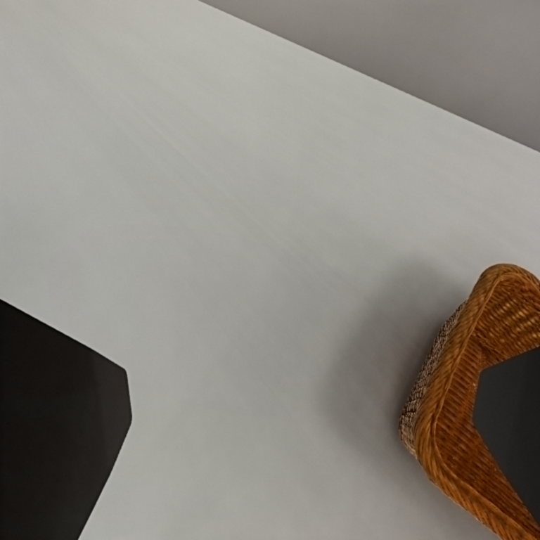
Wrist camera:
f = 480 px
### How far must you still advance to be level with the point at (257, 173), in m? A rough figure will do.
Something like 0.38 meters.

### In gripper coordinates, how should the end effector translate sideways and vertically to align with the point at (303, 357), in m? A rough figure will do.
The gripper should go 0.02 meters right and 0.16 meters down.

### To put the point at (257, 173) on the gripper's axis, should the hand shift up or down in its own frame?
In the gripper's frame, pointing straight at the point at (257, 173) requires the gripper to move down.

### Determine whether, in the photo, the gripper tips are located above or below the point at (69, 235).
The gripper tips appear below the point at (69, 235) in the photo.

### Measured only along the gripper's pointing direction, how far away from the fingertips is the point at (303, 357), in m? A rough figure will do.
The point at (303, 357): 0.27 meters.

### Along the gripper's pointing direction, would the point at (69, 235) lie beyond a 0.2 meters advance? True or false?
true

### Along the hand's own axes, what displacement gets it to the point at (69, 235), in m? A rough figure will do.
The TCP reaches the point at (69, 235) after a tool-frame translation of 0.16 meters left, 0.05 meters down and 0.28 meters forward.

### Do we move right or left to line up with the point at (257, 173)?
Pretty sure it's left.

